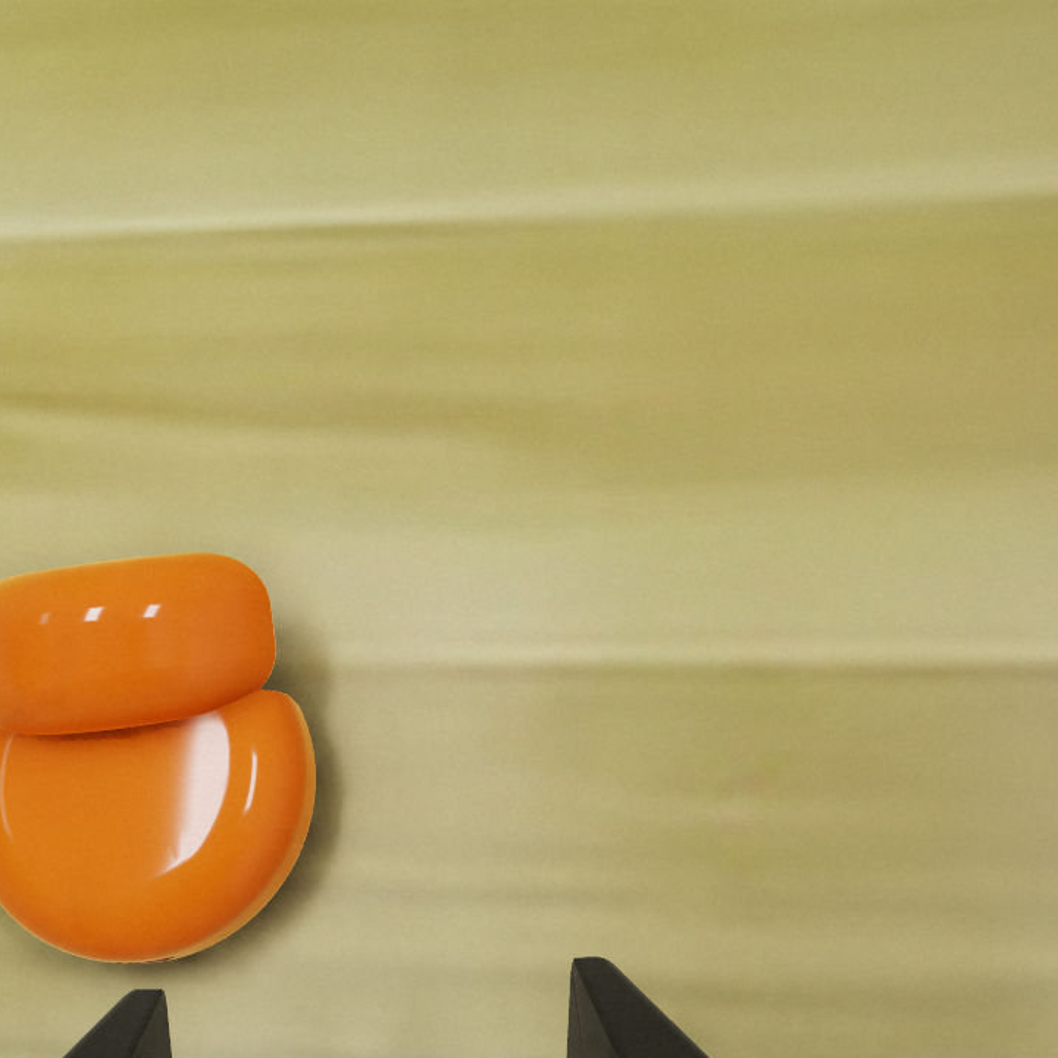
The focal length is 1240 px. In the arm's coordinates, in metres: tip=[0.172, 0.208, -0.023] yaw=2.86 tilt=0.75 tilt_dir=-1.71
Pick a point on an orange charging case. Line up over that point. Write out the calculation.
Orange charging case: pixel (103, 684)
Where the gripper would land: (445, 1028)
Offset right in the image ≈ -0.039 m
Offset up in the image ≈ 0.042 m
Image right, in the arm's axes = (cos(yaw), sin(yaw)) = (cos(2.86), sin(2.86)) = (-0.961, 0.278)
Image up, in the arm's axes = (-sin(yaw), cos(yaw)) = (-0.278, -0.961)
Move = offset right × image right + offset up × image up = -0.039 × (-0.961, 0.278) + 0.042 × (-0.278, -0.961) = (0.026, -0.051) m
Target = tip + move = (0.172, 0.208) + (0.026, -0.051) = (0.198, 0.157) m
Distance to move = √(0.026² + (-0.051)²) = 0.057 m
Lined up to begin with (within 0.02 m)? 0.057 ≥ 0.02, so no
